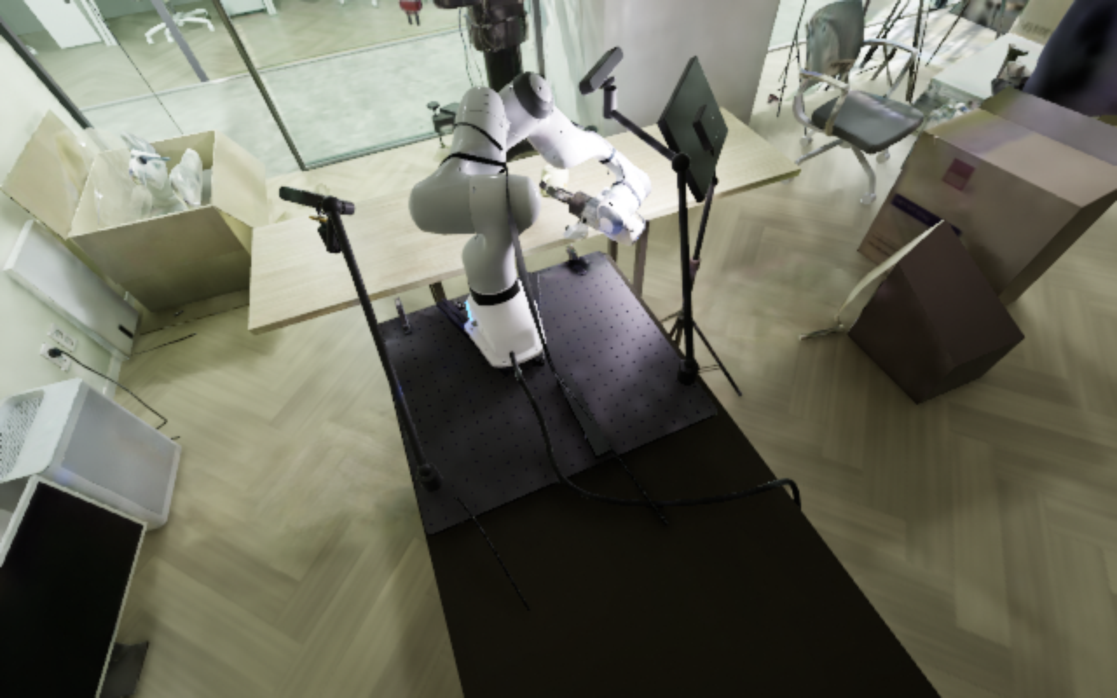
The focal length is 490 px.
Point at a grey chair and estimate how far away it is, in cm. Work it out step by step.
Pixel: (868, 128)
Edges: (804, 68), (913, 130)
Size in the image = √((913 − 804)² + (130 − 68)²) = 125 px
Actual size ≈ 64.9 cm
Depth = focal length × actual size ÷ size in the image = 490 × 64.9 ÷ 125 = 254.4 cm
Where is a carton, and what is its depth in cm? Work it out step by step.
Pixel: (962, 334)
Edges: (883, 262), (972, 381)
Size in the image = √((972 − 883)² + (381 − 262)²) = 149 px
Actual size ≈ 58.4 cm
Depth = focal length × actual size ÷ size in the image = 490 × 58.4 ÷ 149 = 192.1 cm
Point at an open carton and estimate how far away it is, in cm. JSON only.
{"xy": [164, 243], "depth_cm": 224.5}
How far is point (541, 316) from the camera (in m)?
1.267
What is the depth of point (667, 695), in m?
0.769
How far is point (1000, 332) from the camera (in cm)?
176.8
